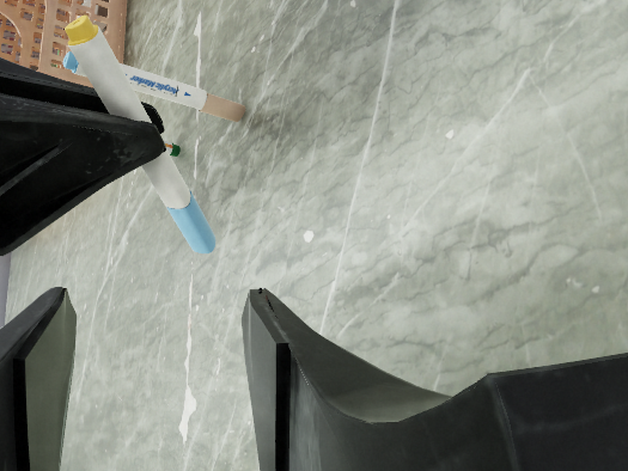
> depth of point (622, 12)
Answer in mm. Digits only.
203
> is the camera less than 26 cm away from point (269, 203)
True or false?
false
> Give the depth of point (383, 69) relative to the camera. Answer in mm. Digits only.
298
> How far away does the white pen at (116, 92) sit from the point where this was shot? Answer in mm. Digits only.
210
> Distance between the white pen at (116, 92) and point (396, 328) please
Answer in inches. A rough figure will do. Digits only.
6
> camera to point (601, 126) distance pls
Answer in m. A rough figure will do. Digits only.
0.21
